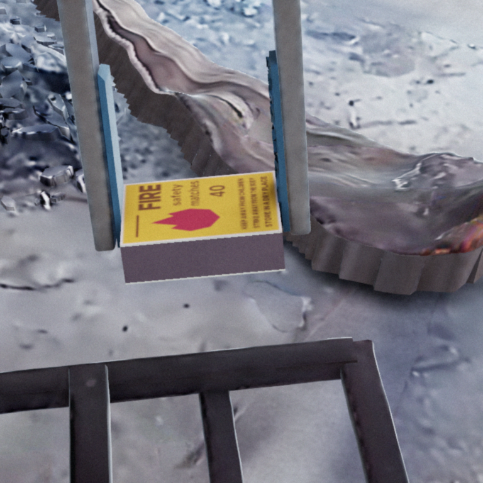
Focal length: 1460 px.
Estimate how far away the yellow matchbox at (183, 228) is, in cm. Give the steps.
Physical span ≈ 4.8 cm
Opposite edges: (120, 234), (281, 220)
Apparent span = √((281 − 120)² + (234 − 220)²) = 162 px
Distance from the camera = focal length × physical span ÷ apparent span = 1460 × 4.8 ÷ 162 = 43.3 cm
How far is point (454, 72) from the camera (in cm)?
87.0
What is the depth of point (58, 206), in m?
0.783
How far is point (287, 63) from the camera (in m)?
0.424
